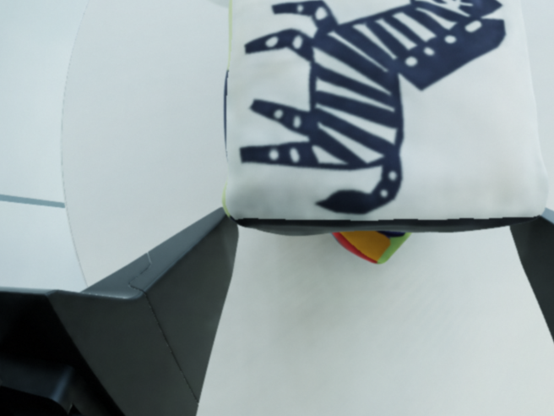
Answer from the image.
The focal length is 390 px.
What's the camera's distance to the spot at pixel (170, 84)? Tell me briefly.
Depth: 0.270 meters.
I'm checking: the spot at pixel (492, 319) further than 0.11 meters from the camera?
Yes
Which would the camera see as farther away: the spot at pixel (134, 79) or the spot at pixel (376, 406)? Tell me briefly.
It's the spot at pixel (134, 79).
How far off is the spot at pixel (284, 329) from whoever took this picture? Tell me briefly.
Its depth is about 0.241 meters.
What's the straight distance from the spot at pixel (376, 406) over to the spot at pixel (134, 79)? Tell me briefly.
Looks like 0.292 meters.
